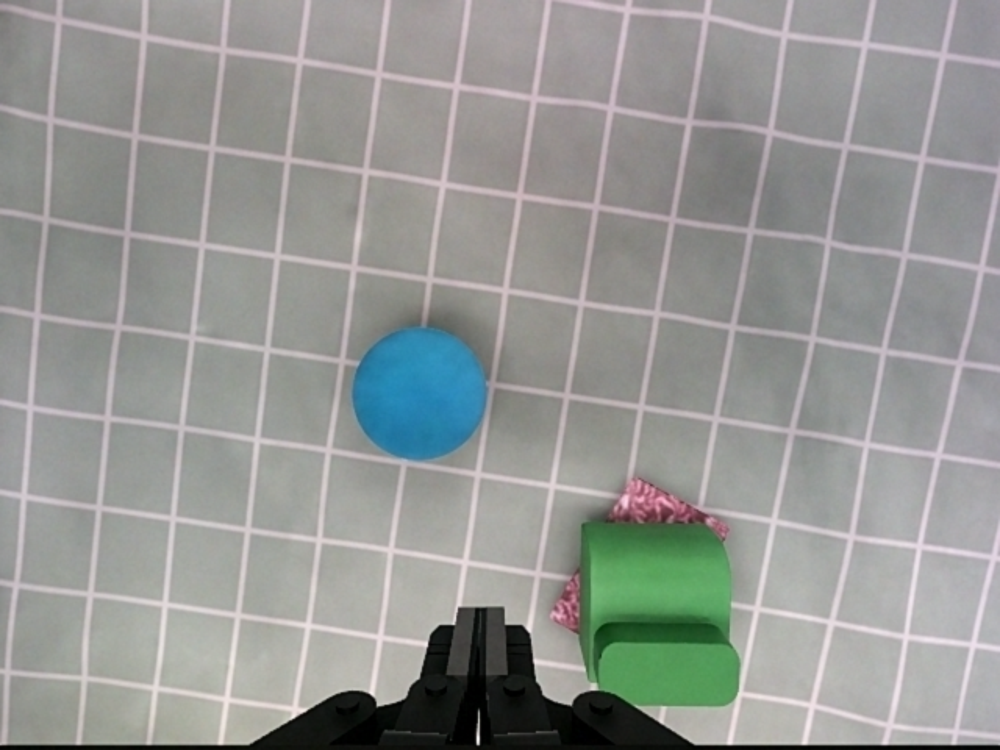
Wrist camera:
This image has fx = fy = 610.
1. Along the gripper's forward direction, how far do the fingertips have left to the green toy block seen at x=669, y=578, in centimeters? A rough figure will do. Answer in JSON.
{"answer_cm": 10}
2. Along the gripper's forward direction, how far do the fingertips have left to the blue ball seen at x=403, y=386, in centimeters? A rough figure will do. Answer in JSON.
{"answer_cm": 8}
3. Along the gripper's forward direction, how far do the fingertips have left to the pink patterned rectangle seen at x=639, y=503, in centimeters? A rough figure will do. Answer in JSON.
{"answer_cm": 14}
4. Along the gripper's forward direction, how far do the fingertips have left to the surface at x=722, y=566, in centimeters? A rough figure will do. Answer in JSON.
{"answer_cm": 10}
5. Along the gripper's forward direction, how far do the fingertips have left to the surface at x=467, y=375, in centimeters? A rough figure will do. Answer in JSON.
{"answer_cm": 9}
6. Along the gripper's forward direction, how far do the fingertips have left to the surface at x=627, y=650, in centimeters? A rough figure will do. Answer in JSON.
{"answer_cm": 8}
